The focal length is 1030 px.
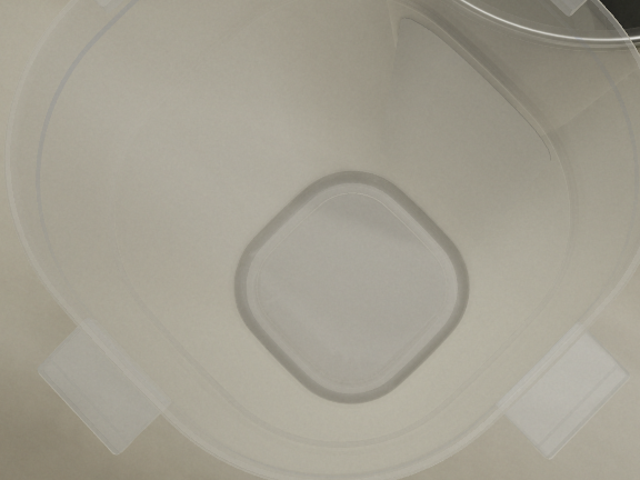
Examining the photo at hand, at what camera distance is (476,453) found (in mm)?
283

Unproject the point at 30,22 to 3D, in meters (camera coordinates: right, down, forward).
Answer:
(-0.085, -0.064, 0.307)

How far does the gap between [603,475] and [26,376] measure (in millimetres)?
163

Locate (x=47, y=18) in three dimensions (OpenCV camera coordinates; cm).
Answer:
(-8.1, -6.6, 30.7)

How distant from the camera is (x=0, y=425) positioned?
29.0cm

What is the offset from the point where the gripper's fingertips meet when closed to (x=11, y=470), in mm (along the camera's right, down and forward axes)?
(-85, 58, 159)

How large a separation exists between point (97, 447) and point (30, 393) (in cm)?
2.4

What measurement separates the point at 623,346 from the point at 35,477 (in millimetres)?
168

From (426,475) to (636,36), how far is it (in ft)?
0.501

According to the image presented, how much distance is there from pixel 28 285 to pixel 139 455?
58 millimetres

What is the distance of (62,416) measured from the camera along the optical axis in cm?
28.9

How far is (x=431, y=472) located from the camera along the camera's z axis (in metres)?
0.283

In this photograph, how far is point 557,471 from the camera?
28.1 centimetres

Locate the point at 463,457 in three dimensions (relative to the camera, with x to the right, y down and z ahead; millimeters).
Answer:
(40, 60, 283)

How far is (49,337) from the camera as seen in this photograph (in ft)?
0.960

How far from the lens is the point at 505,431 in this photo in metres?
0.283

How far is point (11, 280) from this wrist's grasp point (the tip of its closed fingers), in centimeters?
18.9

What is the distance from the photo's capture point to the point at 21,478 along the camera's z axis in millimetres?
287

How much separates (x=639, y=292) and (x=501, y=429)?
55 millimetres

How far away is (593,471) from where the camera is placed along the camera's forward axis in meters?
0.281

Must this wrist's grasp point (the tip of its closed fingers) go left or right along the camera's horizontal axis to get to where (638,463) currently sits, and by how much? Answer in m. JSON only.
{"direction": "right", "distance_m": 0.088}
